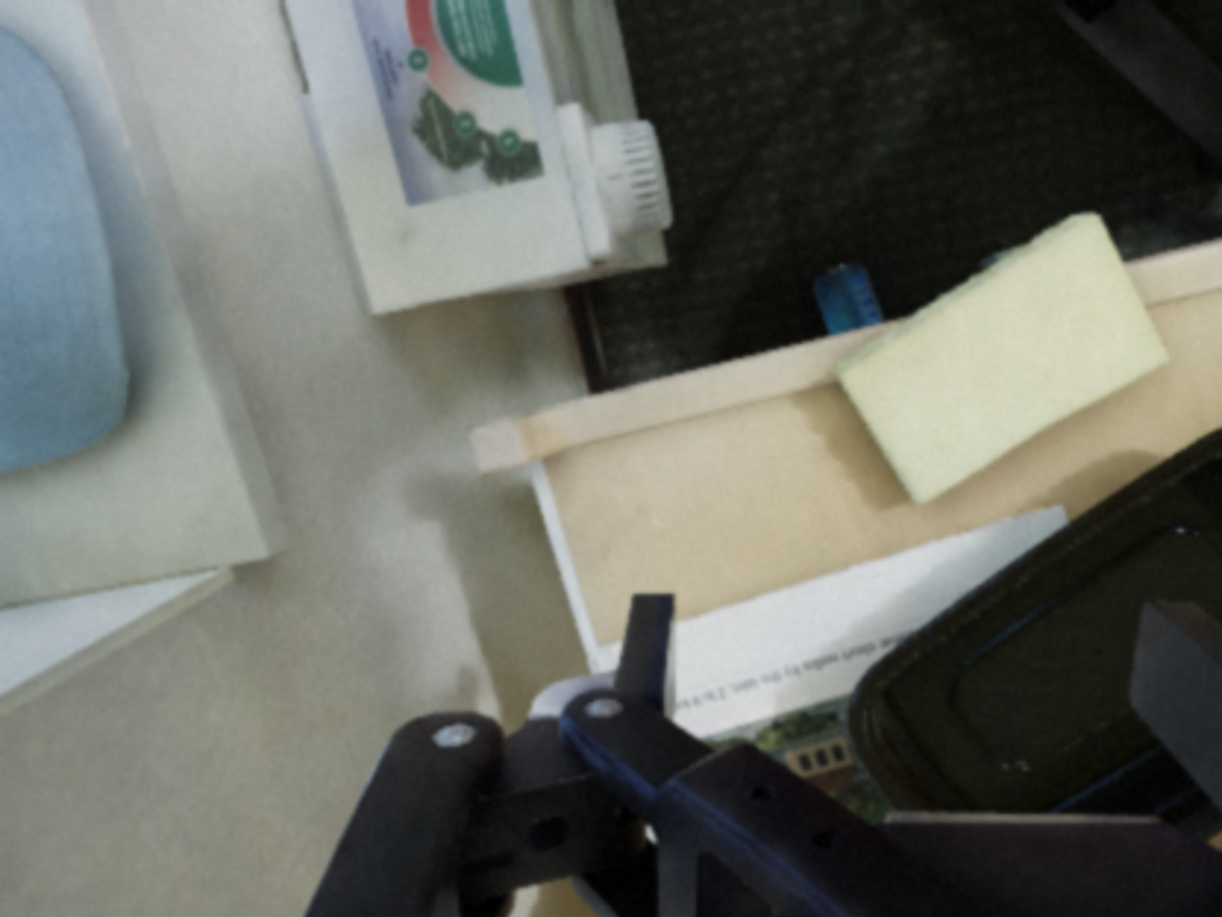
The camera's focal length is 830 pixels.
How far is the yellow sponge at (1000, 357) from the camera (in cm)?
31.9
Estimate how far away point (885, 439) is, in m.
0.34
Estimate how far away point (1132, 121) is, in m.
0.98
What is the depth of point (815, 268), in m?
1.03
